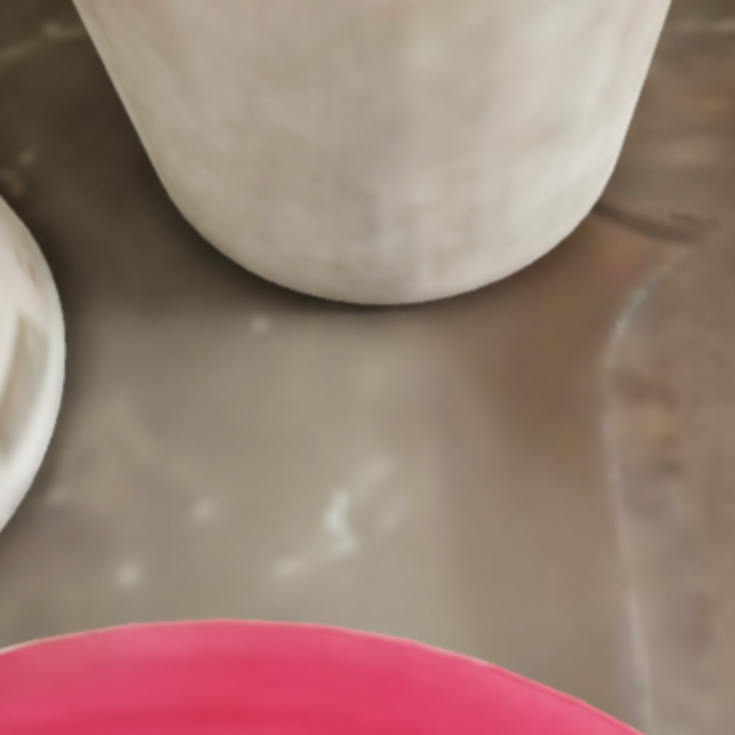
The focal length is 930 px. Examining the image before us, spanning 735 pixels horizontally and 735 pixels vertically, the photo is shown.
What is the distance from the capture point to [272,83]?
0.391 feet

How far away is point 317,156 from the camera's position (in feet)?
0.438

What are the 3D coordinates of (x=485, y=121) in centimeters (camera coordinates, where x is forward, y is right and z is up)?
(12.7, 1.7, 3.5)

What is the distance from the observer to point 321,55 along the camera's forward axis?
11.2 cm

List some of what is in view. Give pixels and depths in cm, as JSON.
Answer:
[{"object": "tub", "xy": [487, 83], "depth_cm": 11.9}]

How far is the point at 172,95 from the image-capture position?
134 mm

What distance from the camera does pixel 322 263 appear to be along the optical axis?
16.7 cm

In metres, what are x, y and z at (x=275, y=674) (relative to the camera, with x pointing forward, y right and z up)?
(0.053, -0.005, -0.017)

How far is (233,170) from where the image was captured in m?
0.146

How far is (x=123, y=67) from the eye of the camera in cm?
13.9

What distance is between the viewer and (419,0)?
10.2cm
